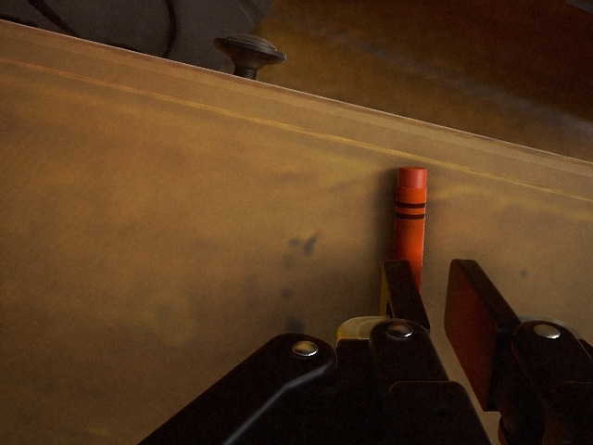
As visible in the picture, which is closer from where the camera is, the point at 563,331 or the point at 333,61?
the point at 563,331

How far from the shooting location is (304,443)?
115 millimetres

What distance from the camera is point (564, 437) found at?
0.314 ft

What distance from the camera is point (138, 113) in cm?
16.6

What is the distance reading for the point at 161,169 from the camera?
0.17 meters

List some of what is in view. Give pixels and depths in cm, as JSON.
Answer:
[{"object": "crayon", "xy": [405, 205], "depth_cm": 16.5}]

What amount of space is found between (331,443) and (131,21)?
838 mm

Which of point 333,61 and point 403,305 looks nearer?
point 403,305

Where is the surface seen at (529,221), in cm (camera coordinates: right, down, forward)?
(6.5, 0.0, 17.4)

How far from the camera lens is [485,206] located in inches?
6.82

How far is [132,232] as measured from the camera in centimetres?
17.3

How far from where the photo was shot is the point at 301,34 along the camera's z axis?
1.645 feet

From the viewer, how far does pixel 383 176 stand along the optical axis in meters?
0.17

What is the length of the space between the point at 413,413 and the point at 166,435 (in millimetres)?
36

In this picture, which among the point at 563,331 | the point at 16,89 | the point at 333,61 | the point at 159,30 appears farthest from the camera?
the point at 159,30

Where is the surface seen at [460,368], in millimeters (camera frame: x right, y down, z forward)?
(48, 43, 183)

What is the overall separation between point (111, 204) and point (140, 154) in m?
0.02

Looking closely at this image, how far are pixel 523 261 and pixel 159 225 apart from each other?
103 millimetres
